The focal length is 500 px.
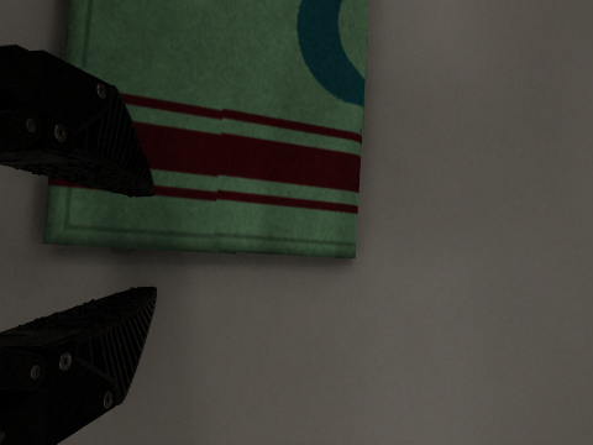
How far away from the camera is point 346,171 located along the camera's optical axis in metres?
0.26

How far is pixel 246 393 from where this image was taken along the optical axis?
0.814 feet

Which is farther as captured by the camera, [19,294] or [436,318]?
[436,318]

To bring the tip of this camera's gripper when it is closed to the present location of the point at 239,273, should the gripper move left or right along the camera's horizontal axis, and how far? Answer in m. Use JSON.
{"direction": "right", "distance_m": 0.033}

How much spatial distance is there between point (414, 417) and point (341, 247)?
111 millimetres

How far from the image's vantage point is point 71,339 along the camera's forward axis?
0.13m

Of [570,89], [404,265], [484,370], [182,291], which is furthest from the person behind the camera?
[570,89]

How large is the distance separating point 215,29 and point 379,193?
120 millimetres

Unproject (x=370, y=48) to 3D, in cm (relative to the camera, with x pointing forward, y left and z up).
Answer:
(28.0, -4.1, 9.7)

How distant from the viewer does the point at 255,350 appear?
0.25 meters

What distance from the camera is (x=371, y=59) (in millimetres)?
281

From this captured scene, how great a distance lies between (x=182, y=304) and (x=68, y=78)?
128 millimetres

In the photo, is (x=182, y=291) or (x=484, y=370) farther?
(x=484, y=370)

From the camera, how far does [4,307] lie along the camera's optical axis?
8.25 inches

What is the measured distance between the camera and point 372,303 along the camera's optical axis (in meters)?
0.28

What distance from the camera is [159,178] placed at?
0.23m

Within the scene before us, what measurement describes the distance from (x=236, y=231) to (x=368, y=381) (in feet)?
0.37

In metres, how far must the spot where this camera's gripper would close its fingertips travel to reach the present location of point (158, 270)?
0.03

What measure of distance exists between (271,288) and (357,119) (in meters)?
0.10

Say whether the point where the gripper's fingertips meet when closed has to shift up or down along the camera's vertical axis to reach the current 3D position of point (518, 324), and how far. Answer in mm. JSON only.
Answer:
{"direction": "down", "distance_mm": 58}

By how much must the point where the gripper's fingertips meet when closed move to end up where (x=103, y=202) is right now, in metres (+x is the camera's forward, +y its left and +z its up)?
(0.012, 0.020, 0.016)

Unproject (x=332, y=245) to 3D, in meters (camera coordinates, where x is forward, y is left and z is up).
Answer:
(0.258, -0.019, -0.012)

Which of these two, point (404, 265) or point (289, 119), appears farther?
point (404, 265)

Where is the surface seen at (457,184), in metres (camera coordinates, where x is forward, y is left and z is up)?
(0.302, -0.098, 0.023)

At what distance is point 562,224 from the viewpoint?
0.34 m

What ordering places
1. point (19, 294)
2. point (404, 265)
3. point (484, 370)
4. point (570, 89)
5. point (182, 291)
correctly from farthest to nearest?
point (570, 89), point (484, 370), point (404, 265), point (182, 291), point (19, 294)

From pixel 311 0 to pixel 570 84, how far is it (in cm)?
20.2
